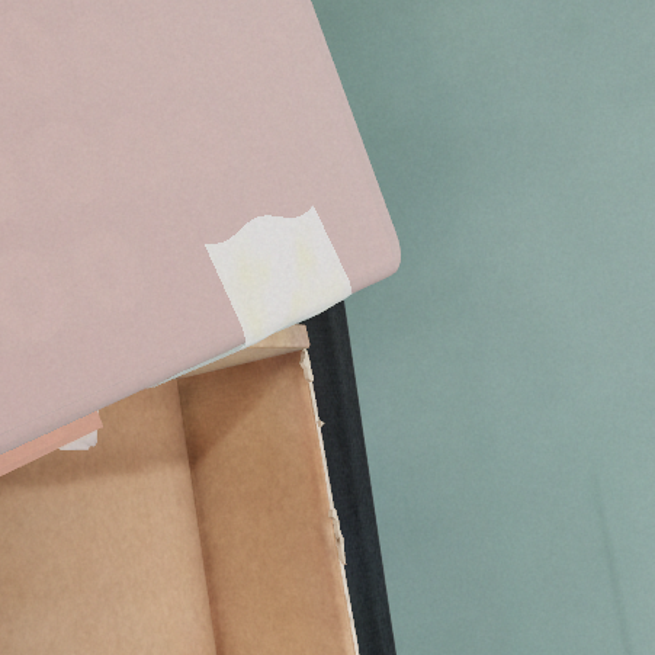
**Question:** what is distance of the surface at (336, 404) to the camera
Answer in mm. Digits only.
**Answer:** 315

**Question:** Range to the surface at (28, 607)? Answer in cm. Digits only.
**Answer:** 20.4

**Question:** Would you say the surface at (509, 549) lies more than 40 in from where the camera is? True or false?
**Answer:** false

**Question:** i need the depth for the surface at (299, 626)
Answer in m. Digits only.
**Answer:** 0.235

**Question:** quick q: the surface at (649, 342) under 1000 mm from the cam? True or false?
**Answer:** true

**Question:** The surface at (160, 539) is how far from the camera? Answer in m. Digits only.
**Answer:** 0.239

